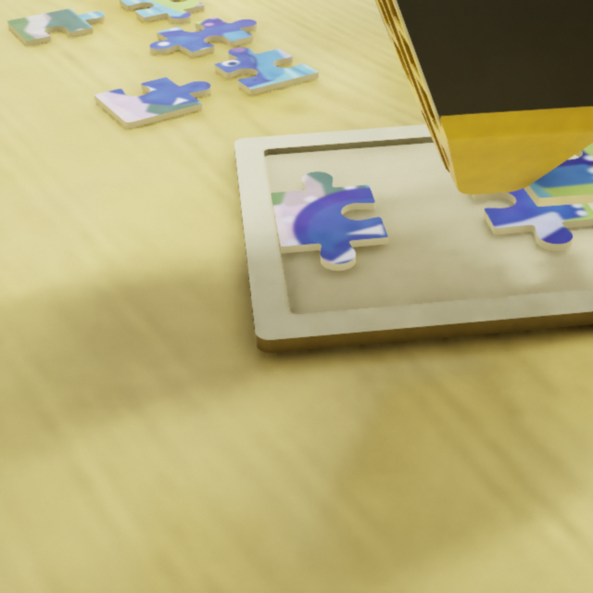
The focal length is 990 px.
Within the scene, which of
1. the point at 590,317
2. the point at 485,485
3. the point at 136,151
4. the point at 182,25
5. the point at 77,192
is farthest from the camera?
the point at 182,25

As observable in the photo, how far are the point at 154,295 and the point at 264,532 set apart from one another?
84mm

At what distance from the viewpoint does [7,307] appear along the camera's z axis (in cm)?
24.5

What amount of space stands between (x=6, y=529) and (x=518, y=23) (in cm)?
13.1

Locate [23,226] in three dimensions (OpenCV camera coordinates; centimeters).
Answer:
(-7.6, -2.0, 27.8)

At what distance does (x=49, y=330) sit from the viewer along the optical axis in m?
0.236

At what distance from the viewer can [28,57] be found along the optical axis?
1.271 ft

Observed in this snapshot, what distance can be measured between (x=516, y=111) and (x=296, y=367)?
74mm

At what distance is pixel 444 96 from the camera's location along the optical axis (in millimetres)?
182

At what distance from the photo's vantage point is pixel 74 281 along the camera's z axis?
25.3cm

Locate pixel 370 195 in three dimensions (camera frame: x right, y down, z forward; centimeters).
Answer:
(2.0, -2.8, 27.4)

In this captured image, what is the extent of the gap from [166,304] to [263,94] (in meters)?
0.130

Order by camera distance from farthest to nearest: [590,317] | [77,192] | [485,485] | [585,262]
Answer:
1. [77,192]
2. [585,262]
3. [590,317]
4. [485,485]

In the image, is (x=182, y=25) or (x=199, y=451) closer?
(x=199, y=451)

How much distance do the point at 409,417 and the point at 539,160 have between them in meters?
0.059

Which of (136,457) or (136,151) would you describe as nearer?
(136,457)

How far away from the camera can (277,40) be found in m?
0.394

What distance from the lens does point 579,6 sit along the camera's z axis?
0.174 metres

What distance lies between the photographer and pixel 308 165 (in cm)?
29.7

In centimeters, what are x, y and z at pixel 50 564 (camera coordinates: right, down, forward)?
(-4.4, 4.8, 17.7)

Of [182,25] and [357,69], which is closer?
[357,69]

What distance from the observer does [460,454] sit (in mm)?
196
